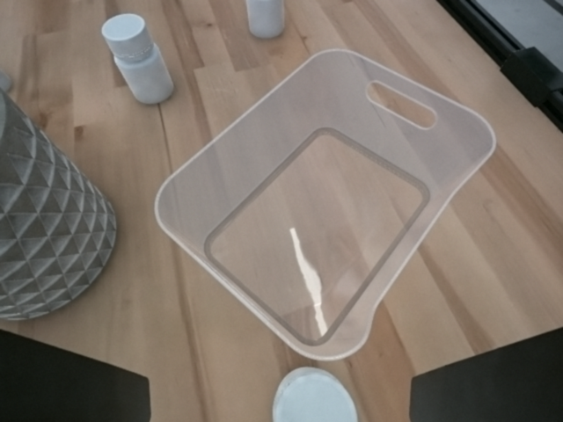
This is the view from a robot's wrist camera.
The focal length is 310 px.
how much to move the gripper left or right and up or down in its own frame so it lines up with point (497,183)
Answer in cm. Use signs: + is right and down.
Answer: 19.4, -4.6
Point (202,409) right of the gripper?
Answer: no
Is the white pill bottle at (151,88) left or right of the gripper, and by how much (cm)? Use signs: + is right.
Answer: -13.0
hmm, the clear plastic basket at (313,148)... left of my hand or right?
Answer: right
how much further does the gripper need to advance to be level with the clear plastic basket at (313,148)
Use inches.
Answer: 9.0
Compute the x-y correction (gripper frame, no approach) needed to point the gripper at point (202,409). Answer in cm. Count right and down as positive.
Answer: -5.2, 10.0
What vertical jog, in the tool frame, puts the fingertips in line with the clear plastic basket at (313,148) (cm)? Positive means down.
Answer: -7.9
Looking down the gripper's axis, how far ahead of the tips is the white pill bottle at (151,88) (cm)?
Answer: 25.2
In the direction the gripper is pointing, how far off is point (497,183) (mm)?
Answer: 206
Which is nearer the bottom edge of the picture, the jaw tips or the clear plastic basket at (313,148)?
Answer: the jaw tips
